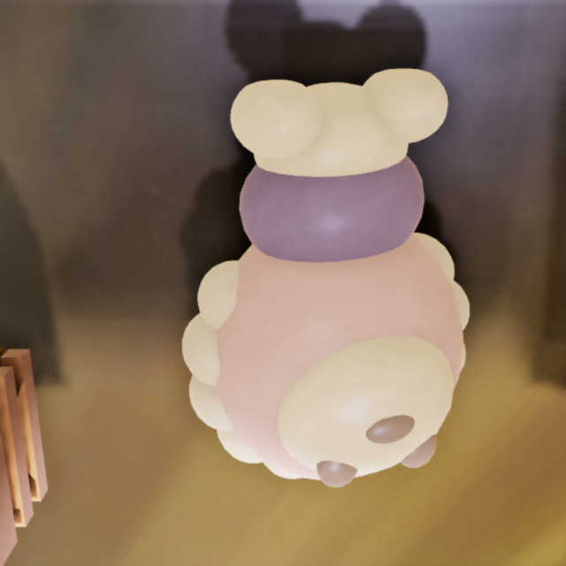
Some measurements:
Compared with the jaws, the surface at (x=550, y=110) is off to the right.
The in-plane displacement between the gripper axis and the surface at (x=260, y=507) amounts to 0.7 centimetres left and 2.5 centimetres down.
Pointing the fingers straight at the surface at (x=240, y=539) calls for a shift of 1.0 centimetres left and 3.2 centimetres down.
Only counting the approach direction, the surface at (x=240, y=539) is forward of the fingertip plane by 2.1 centimetres.
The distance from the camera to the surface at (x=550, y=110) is 6.4 centimetres.
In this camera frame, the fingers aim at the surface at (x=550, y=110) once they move up.
